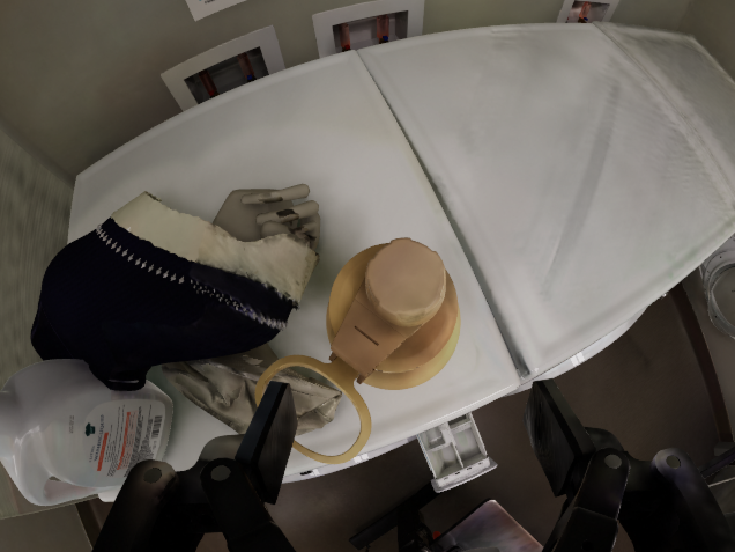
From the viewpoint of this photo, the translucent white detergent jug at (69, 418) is 21.8 centimeters away.
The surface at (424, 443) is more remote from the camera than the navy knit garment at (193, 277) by 30.0 centimeters.
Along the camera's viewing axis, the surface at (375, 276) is 15.8 centimeters out.
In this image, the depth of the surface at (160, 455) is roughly 36.4 centimeters.
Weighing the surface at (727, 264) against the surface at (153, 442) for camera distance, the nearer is the surface at (153, 442).
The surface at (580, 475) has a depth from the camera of 6.7 centimeters.
